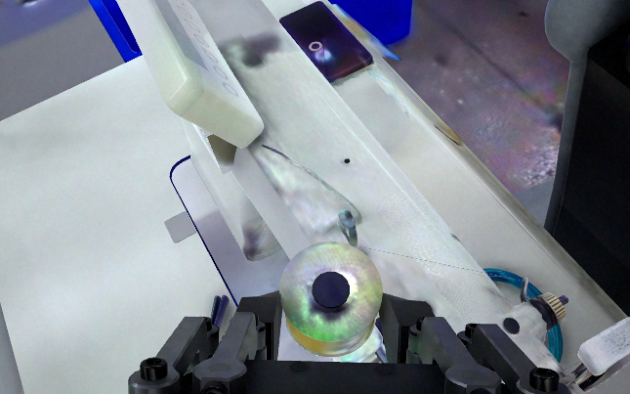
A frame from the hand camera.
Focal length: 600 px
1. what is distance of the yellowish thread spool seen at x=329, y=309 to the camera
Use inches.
around 8.4 inches
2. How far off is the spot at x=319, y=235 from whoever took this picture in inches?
around 13.5 inches
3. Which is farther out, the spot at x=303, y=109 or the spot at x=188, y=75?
the spot at x=303, y=109
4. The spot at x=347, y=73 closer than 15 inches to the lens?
no
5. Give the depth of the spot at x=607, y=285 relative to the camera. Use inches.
around 31.1 inches
